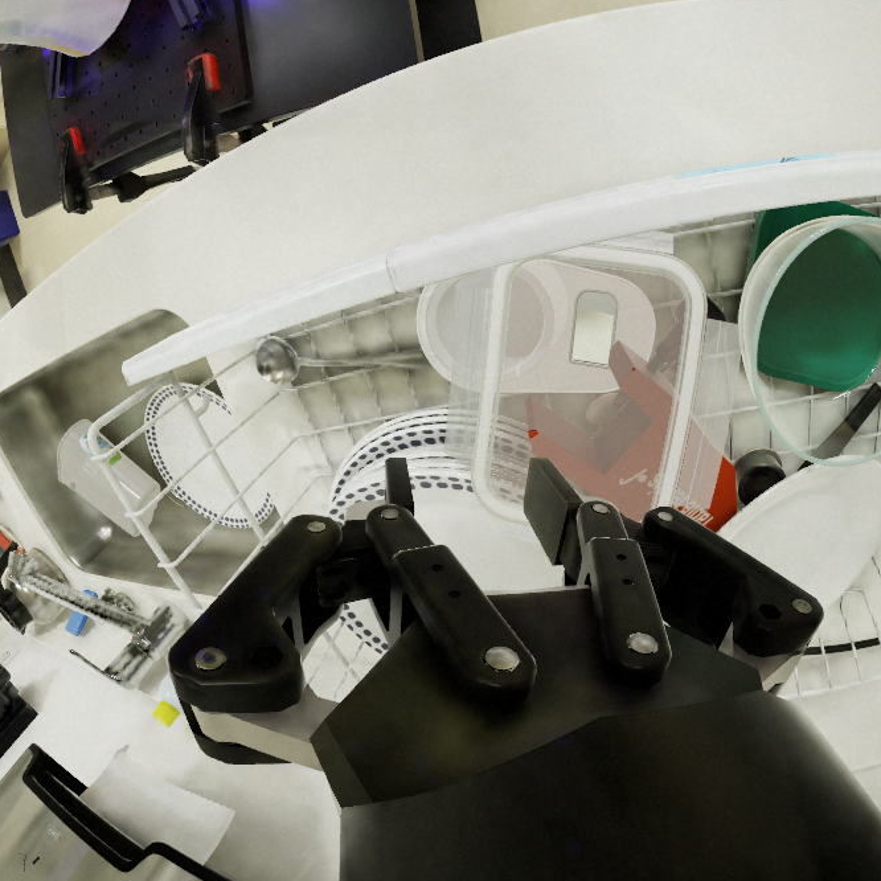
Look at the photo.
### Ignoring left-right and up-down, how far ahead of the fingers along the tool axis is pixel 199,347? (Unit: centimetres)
12.6 centimetres or so.

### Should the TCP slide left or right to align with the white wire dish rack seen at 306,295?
Left, as far as I can tell.

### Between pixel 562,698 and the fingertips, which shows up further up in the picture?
In the picture, the fingertips appear further up.

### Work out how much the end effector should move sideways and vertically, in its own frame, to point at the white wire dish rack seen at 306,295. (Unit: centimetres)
Go 6.6 centimetres to the left and 5.5 centimetres up.

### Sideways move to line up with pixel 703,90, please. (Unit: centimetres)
Approximately 17.3 centimetres to the right.

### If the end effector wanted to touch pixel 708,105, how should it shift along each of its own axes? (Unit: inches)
Measured from the fingertips in the gripper frame, pixel 708,105 lies 7.0 inches to the right, 7.5 inches up and 4.7 inches forward.

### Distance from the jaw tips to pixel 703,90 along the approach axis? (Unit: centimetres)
11.9 centimetres in the pointing direction.

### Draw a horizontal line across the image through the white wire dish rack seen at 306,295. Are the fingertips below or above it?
In the image, the fingertips are below the white wire dish rack seen at 306,295.

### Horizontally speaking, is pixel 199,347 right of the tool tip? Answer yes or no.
no

